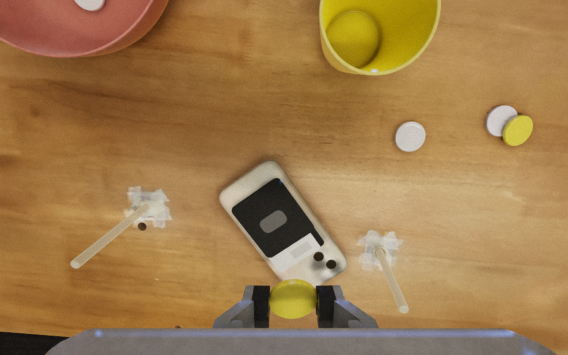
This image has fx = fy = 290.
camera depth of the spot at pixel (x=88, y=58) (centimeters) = 27.1
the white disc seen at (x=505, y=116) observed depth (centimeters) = 27.4
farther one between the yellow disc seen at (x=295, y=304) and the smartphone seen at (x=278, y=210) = smartphone
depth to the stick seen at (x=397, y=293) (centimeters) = 23.2
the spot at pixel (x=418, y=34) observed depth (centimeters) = 20.1
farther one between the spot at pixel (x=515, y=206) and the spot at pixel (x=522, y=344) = spot at pixel (x=515, y=206)
